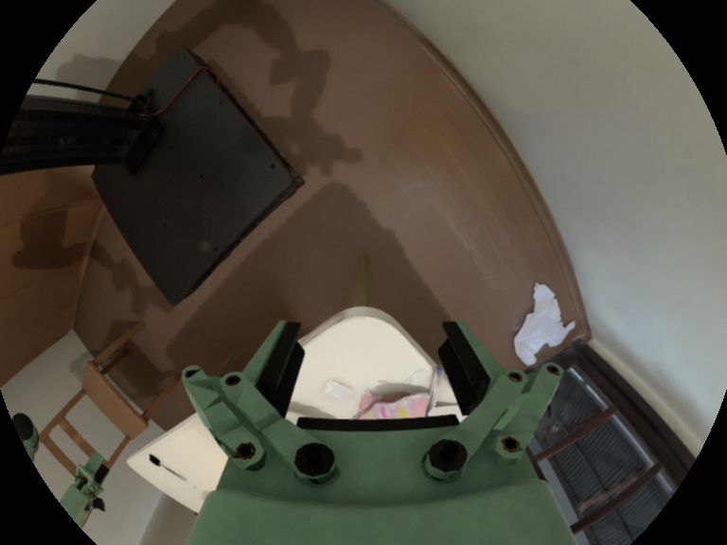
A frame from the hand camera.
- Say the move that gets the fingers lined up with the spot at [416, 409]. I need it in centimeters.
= right 5.3, down 14.5
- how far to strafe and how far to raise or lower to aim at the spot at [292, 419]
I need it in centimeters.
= left 8.1, down 15.0
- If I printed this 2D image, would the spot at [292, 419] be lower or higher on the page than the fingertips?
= lower
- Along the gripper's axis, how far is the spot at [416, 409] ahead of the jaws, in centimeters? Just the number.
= 6.0
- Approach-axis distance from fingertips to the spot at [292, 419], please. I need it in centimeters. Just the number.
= 4.7
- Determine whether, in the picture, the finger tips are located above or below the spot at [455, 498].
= above
